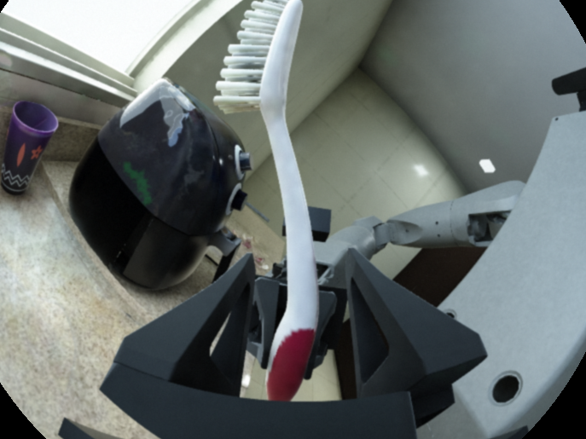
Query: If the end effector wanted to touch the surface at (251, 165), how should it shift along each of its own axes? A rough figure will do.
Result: left: 3 in, then down: 2 in, then forward: 10 in
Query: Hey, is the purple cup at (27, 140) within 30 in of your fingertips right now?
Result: yes
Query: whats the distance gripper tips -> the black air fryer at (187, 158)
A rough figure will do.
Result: 9 in
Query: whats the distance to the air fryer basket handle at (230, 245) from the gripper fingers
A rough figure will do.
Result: 11 in
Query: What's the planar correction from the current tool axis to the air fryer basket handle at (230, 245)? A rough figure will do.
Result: left: 4 in, then down: 7 in
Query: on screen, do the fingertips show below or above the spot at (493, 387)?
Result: above
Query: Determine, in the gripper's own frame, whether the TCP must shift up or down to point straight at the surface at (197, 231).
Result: down
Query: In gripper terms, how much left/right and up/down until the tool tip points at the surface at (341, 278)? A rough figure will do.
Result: right: 3 in, then down: 8 in
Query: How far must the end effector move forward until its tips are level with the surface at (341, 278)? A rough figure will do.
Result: 7 in
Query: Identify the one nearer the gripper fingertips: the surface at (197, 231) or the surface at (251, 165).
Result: the surface at (197, 231)
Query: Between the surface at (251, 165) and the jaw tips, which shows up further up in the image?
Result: the surface at (251, 165)
